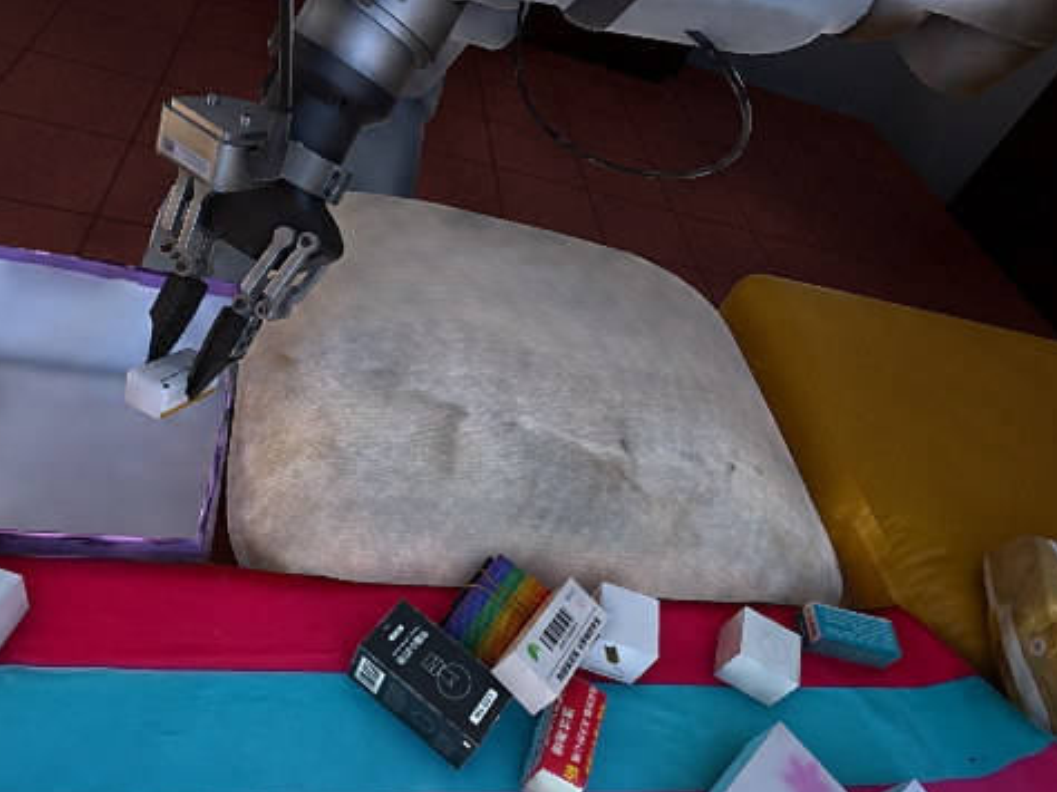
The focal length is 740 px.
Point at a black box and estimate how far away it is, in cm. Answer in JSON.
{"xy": [400, 670], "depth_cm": 40.2}
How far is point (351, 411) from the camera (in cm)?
49.6
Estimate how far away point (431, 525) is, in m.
0.483
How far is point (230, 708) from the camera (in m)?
0.397
